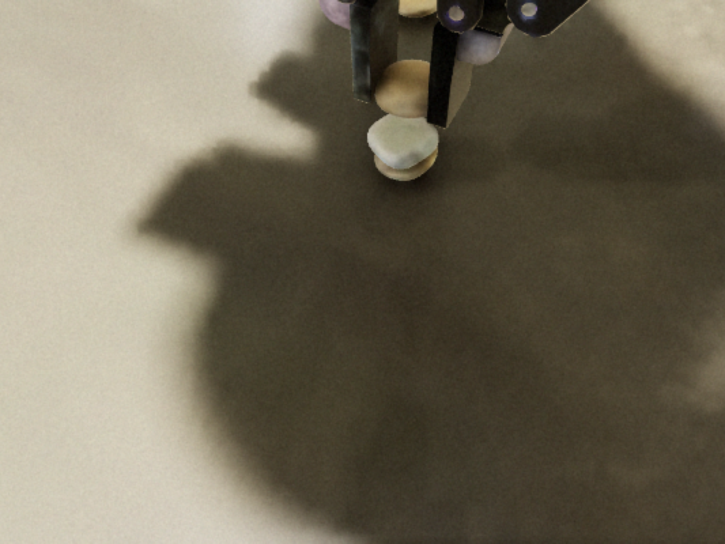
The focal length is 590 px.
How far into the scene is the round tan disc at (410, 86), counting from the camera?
roughly 192 millimeters
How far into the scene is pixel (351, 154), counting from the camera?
roughly 237 millimeters
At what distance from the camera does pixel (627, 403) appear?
roughly 181 millimeters
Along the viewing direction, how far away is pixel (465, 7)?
roughly 151 millimeters
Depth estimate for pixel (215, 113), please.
roughly 252 millimeters
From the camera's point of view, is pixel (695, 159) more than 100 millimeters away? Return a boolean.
true
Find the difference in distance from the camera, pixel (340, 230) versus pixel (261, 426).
roughly 37 millimeters
